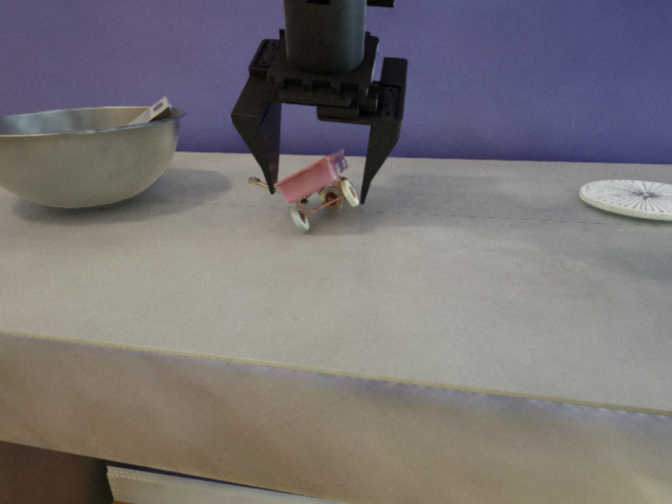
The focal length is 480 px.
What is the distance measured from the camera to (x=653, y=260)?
0.31m

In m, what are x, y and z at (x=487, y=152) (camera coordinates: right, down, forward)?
(0.195, -0.129, 0.616)

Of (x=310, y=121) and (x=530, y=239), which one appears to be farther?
(x=310, y=121)

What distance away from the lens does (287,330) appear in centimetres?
24.4

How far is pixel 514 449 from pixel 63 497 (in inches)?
37.76

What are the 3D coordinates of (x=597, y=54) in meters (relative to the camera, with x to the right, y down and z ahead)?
(0.302, -0.228, 0.550)

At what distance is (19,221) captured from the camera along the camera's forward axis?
41.0 cm

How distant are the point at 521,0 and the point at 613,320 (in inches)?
17.45

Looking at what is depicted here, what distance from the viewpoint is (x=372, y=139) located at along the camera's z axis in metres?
0.34

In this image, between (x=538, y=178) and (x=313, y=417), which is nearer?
(x=313, y=417)

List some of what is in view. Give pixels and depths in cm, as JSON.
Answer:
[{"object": "metal bowl", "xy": [133, 158], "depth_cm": 40.8}, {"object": "red wagon", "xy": [319, 170], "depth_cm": 34.1}, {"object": "white round coaster", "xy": [606, 192], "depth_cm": 42.9}]

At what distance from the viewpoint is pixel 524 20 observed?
0.55 metres

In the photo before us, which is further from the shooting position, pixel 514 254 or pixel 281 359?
pixel 514 254

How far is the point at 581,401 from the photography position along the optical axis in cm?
19.3

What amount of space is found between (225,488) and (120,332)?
0.84 m

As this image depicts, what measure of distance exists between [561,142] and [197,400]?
0.54 m

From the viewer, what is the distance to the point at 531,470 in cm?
21.2

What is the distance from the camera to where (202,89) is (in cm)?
65.2
